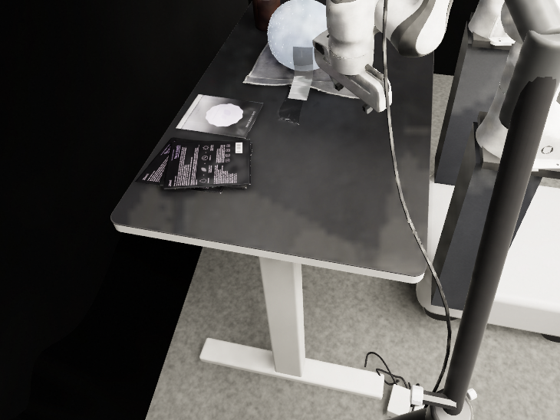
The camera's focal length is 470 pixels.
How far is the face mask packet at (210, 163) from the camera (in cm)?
97.9
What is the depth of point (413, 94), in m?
1.19
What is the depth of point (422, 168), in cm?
100.3
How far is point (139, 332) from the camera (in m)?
1.53
